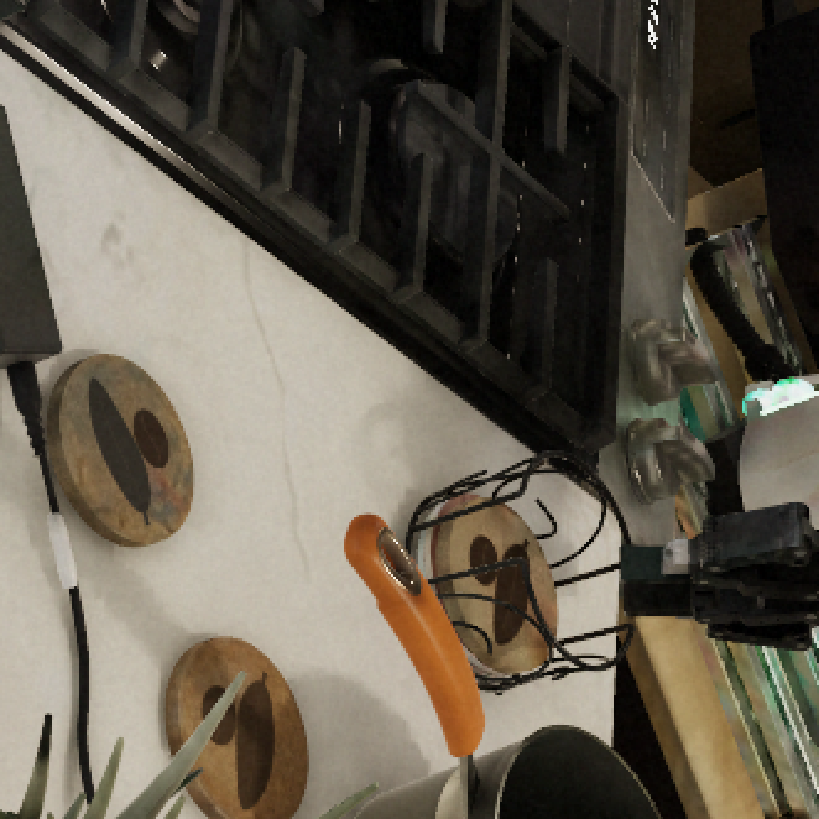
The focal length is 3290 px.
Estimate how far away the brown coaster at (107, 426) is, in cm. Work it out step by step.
True span ≈ 9.7 cm
Opposite edges: (76, 364), (163, 538)
Span in pixels = √((163 - 76)² + (538 - 364)²) = 195 px
Depth = focal length · true span / span in pixels = 3290 · 9.7 / 195 = 163.7 cm
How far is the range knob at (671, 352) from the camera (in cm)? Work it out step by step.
True span ≈ 4.4 cm
Opposite edges: (633, 369), (700, 340)
Span in pixels = √((700 - 633)² + (369 - 340)²) = 73 px
Depth = focal length · true span / span in pixels = 3290 · 4.4 / 73 = 198.3 cm
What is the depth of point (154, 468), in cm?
163.5
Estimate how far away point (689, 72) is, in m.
2.229
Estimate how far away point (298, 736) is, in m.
1.659
